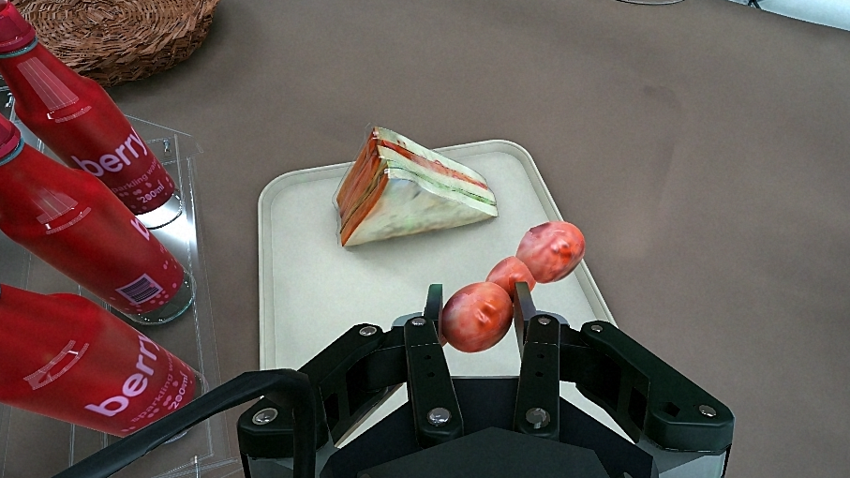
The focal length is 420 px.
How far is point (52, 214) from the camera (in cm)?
22.1
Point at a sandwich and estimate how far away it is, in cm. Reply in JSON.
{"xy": [371, 198], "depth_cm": 31.4}
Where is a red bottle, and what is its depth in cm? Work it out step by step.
Pixel: (88, 248)
Edge pixels: (63, 274), (116, 196)
Apparent span = √((116 − 63)² + (274 − 196)²) = 94 px
True span ≈ 5.4 cm
Distance from the camera = focal length × true span ÷ apparent span = 420 × 5.4 ÷ 94 = 24.1 cm
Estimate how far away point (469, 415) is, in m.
0.118
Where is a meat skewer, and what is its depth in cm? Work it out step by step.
Pixel: (534, 259)
Edge pixels: (449, 343), (573, 225)
Apparent span = √((573 − 449)² + (343 − 225)²) = 171 px
True span ≈ 8.9 cm
Distance from the camera = focal length × true span ÷ apparent span = 420 × 8.9 ÷ 171 = 21.9 cm
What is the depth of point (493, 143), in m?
0.453
